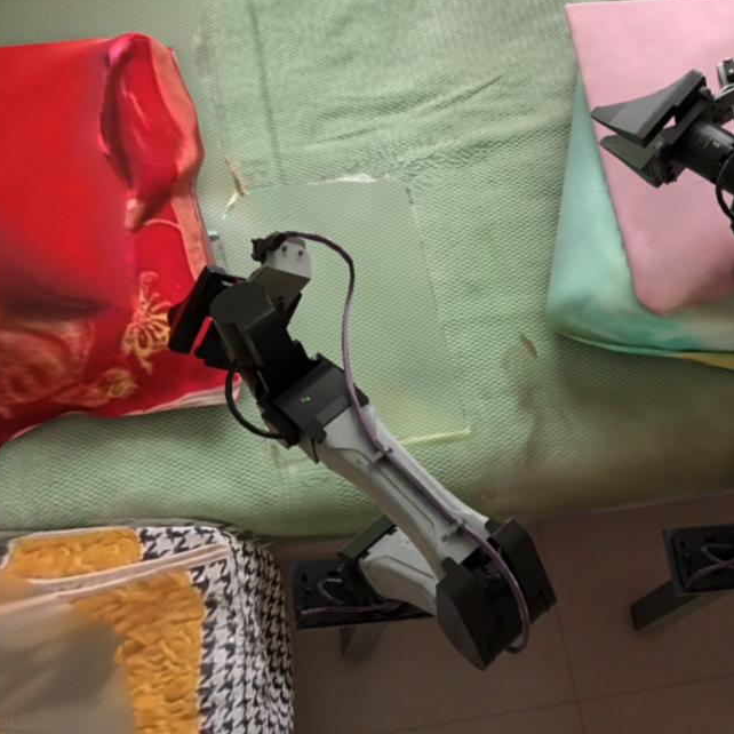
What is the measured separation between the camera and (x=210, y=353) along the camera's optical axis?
1283 millimetres

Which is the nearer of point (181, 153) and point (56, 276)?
point (56, 276)

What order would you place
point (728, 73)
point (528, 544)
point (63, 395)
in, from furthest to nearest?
point (63, 395)
point (728, 73)
point (528, 544)

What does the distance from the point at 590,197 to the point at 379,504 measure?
626 millimetres

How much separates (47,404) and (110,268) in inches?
7.11

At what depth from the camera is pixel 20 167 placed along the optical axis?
5.042 ft

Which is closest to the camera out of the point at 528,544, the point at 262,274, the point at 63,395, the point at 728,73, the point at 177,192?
the point at 528,544

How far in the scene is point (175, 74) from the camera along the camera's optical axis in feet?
5.464

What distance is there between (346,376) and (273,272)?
160 mm

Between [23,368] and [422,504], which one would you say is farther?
[23,368]

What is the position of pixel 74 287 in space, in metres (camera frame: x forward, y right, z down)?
(1.486, -0.352, -0.096)

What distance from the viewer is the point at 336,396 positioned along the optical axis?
114.8cm

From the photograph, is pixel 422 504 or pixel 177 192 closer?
pixel 422 504

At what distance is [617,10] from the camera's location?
1.653m

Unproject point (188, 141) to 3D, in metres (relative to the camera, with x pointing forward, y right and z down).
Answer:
(1.615, -0.234, -0.296)

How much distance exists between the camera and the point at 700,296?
1.498 m

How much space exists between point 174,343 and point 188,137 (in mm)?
435

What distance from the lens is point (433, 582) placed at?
46.67 inches

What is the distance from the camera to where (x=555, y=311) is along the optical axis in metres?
1.573

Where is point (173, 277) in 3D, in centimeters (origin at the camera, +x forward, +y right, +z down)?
(152.6, -23.9, -11.1)

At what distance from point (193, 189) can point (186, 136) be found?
71mm

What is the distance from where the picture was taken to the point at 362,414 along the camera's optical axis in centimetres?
113.0

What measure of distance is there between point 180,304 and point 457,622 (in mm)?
473
